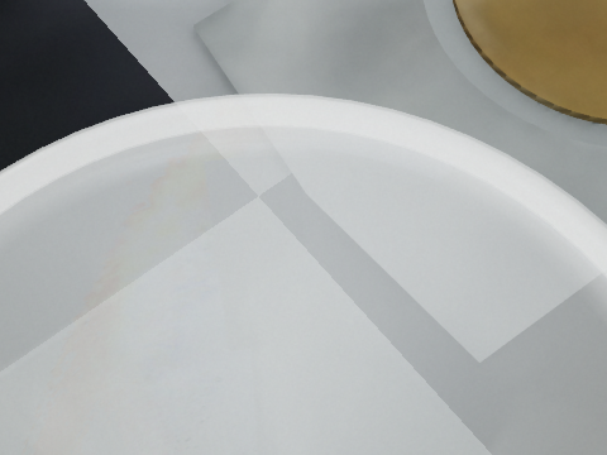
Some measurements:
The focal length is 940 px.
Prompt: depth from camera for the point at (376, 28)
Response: 0.222 meters.

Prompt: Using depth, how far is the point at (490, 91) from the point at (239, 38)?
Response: 0.059 meters.

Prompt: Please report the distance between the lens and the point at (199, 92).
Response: 0.216 meters.

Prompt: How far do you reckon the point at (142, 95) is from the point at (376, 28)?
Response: 0.057 meters.

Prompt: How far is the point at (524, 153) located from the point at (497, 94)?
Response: 0.016 meters.

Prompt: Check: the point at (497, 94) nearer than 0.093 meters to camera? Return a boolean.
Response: False

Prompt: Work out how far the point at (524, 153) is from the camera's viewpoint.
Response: 0.207 meters.

